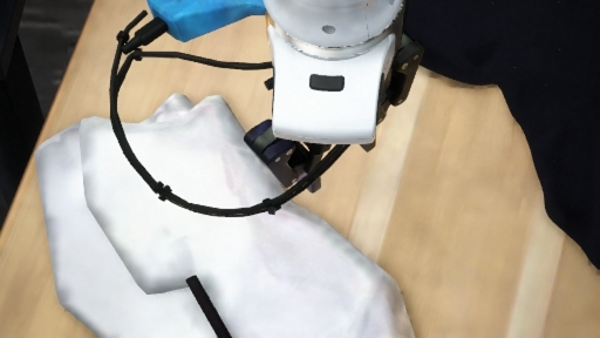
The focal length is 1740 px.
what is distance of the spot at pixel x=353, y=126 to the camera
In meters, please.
1.04 meters.
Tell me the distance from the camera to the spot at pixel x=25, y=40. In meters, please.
2.61 meters.
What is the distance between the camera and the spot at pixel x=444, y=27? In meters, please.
1.41 meters.
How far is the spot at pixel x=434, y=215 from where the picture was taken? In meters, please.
1.33 meters.
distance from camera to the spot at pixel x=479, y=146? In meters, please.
1.36 meters.
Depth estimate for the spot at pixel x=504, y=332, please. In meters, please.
1.29 meters.
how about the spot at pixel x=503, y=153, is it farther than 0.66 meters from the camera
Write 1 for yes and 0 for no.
1
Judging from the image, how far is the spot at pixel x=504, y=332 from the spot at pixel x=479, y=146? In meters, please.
0.16 meters.
